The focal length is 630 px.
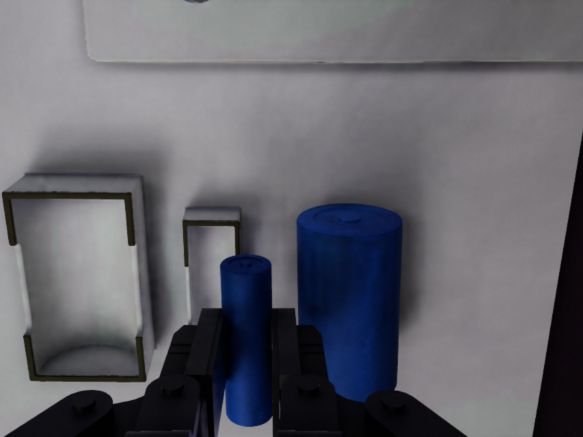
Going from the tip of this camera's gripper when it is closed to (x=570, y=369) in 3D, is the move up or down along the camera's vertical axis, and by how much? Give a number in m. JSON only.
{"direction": "down", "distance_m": 0.020}

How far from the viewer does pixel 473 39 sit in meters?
0.18

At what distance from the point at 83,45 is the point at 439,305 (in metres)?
0.15

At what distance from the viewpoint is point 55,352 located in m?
0.22

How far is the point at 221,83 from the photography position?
0.20 metres

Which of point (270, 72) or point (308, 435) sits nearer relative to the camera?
point (308, 435)

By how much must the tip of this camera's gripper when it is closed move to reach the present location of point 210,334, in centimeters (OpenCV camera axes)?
(-0.9, -0.7, -1.4)

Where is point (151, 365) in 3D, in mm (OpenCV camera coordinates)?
(-51, 54, 229)

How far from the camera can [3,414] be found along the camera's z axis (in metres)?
0.23

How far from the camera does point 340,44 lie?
7.10 inches

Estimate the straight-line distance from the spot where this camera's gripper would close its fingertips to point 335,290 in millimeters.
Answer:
31

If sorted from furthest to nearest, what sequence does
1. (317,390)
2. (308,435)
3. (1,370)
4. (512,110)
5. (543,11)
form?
(1,370) → (512,110) → (543,11) → (317,390) → (308,435)

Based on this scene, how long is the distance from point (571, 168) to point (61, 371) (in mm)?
182

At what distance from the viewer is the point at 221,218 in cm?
19.9

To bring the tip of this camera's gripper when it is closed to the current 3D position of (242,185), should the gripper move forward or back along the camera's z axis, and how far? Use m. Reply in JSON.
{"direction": "forward", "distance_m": 0.029}

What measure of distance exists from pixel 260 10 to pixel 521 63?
8.4 cm

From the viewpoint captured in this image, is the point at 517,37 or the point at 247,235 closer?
the point at 517,37

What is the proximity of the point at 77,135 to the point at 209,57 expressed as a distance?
53 mm

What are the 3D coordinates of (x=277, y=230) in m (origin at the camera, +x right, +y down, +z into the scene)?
(-0.005, 0.004, 0.213)

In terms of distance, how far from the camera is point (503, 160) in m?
0.21

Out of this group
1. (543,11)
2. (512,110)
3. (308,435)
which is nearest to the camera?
(308,435)

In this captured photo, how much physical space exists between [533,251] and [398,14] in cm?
9.6

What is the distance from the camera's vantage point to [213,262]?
21.6cm

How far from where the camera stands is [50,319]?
0.21 metres

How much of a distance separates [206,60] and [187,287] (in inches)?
2.94

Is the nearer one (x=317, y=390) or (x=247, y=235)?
(x=317, y=390)

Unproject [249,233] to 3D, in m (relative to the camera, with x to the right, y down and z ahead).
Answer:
(-0.014, 0.005, 0.213)
